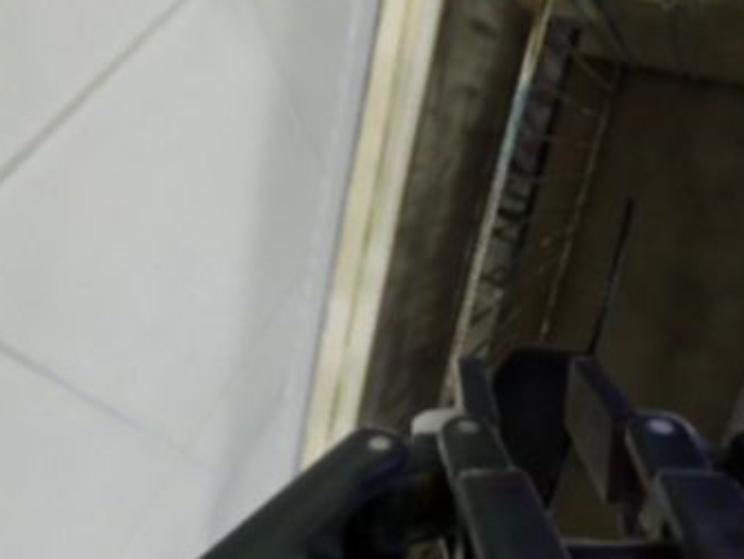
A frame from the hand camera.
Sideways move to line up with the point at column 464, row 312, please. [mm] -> Left: 15 millimeters
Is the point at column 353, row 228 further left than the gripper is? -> Yes
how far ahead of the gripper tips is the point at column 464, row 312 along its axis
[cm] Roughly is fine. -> 3 centimeters
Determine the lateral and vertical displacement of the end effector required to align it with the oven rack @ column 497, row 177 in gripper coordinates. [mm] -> Left: 6 millimeters, up: 56 millimeters
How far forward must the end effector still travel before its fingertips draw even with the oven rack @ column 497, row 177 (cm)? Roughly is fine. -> 3 centimeters
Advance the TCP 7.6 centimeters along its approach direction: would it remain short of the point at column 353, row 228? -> No
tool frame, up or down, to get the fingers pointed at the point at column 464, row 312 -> Up
